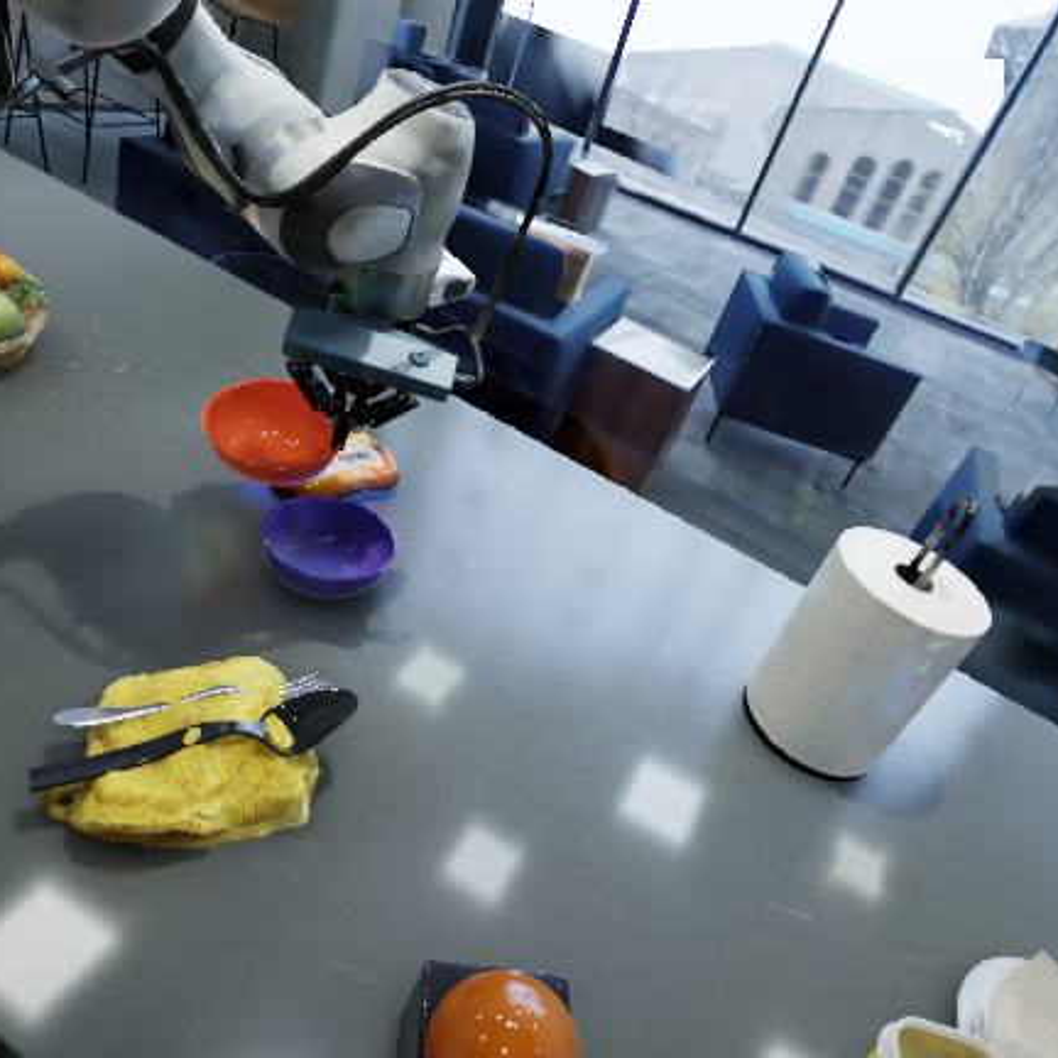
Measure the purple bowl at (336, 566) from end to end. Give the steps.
Physical span ~ 14.1 cm
Edge pixels: (262, 547), (396, 547)
Span in pixels = 396 - 262 = 134 px
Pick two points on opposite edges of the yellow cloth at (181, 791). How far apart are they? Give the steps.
Physical span ~ 7.1 cm
Edge pixels: (172, 754), (195, 847)
Span in pixels = sqrt((195 - 172)**2 + (847 - 754)**2) = 96 px
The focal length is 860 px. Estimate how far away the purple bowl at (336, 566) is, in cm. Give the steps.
Depth = focal length * physical span / span in pixels = 860 * 14.1 / 134 = 90.5 cm
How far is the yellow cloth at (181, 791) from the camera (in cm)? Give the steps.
Depth = focal length * physical span / span in pixels = 860 * 7.1 / 96 = 63.6 cm
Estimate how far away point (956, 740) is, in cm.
101.9
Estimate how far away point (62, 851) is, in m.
0.588
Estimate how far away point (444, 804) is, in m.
0.717
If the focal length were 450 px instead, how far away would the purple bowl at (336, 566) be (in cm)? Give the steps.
Depth = focal length * physical span / span in pixels = 450 * 14.1 / 134 = 47.4 cm
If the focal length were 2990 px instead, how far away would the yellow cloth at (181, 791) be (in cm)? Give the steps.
Depth = focal length * physical span / span in pixels = 2990 * 7.1 / 96 = 221.1 cm
